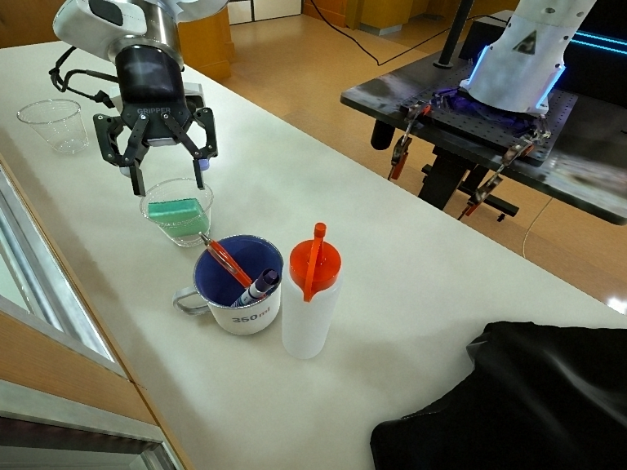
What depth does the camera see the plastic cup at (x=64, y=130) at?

50.5 cm.

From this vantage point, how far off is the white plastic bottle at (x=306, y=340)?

27.9 cm.

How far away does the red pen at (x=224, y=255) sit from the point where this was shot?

31.0 cm.

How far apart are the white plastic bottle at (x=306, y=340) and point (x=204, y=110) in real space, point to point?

31.8 cm.

